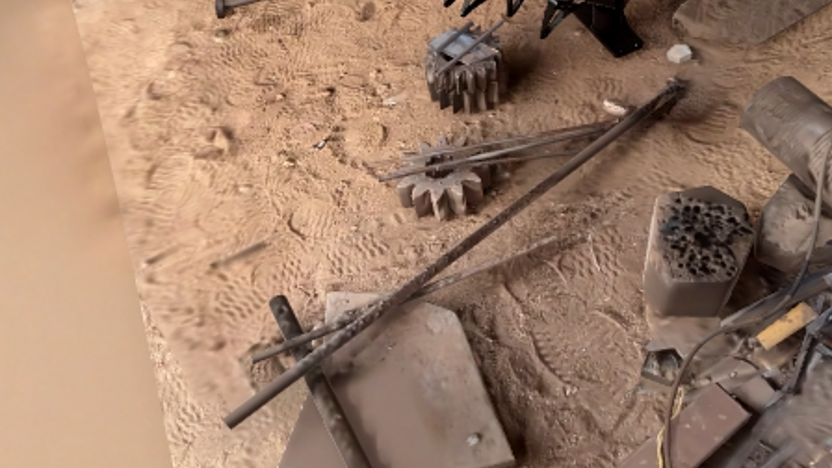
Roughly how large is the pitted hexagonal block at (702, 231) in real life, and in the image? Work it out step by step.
Actual size: about 22.5 cm
Opposite edges: (690, 317), (709, 185)
Size in the image = sqrt((709 - 690)^2 + (317 - 185)^2) = 133 px
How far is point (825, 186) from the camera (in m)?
1.185
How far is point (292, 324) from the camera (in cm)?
131.5
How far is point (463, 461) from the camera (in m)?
1.147
